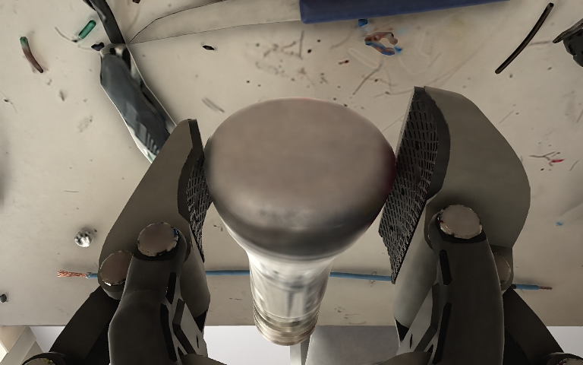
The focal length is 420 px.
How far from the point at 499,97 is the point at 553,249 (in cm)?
12.8

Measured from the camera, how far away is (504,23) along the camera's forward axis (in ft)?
0.703

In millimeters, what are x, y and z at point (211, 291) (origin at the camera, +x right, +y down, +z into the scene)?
(-63, 86, 334)

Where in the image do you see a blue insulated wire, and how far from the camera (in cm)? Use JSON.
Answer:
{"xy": [365, 277], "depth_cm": 30.8}

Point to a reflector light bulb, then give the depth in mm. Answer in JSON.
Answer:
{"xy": [316, 157], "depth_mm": 109}

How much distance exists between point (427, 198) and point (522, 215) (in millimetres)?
19

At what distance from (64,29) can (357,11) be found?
0.512 feet

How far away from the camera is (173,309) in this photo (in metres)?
0.077

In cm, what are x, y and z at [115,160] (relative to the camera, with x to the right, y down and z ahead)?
(-11.3, -1.4, 27.1)

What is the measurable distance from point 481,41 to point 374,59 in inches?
2.18

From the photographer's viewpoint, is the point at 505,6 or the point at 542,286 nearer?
the point at 505,6

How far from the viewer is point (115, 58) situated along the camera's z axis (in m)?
0.221

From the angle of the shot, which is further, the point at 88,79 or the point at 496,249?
the point at 88,79

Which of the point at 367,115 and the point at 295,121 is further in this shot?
the point at 367,115

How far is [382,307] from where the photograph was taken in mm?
334

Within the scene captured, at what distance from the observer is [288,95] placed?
0.241 m

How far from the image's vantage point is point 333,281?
0.321 m

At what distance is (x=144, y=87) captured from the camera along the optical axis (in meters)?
0.239

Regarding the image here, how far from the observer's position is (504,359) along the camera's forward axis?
0.089 meters
